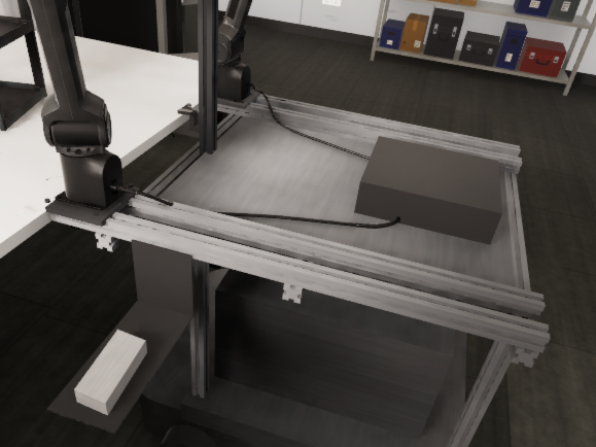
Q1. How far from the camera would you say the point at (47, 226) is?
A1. 2.09 m

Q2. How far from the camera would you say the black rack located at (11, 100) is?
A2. 1.21 m

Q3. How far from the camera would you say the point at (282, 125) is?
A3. 1.31 m

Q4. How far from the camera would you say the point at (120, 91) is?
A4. 1.37 m

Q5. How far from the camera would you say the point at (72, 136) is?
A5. 0.82 m

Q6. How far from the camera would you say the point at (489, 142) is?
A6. 1.31 m

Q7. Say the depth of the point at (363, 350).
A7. 1.06 m

